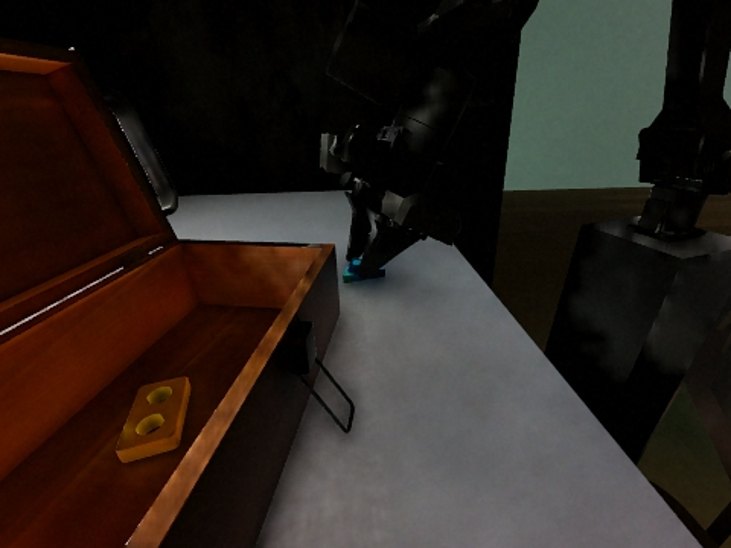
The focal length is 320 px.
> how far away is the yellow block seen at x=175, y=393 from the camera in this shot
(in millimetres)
Approximately 187 mm.
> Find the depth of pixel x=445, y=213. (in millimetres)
252 mm.
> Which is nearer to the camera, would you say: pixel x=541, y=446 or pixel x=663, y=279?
Pixel x=541, y=446 is nearer the lens.
